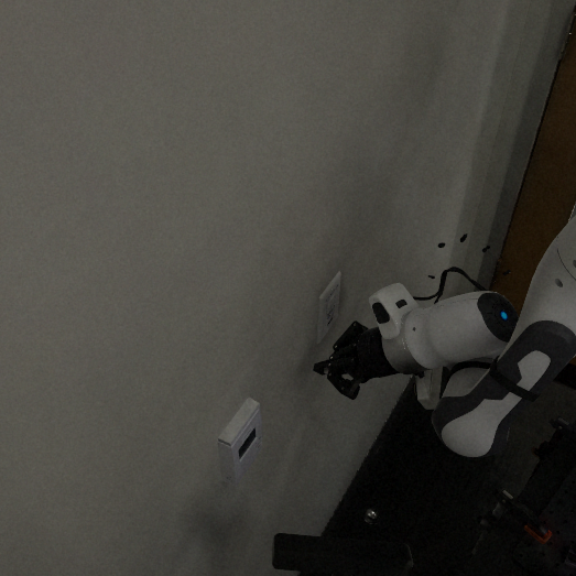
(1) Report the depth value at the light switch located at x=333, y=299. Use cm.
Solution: Approximately 122.5cm
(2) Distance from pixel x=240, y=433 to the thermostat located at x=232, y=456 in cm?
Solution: Approximately 3.4cm
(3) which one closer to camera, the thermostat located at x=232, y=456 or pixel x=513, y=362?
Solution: Pixel x=513, y=362
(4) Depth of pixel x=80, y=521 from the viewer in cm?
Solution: Approximately 74.6cm
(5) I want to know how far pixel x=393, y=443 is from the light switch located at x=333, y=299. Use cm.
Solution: Approximately 120.1cm
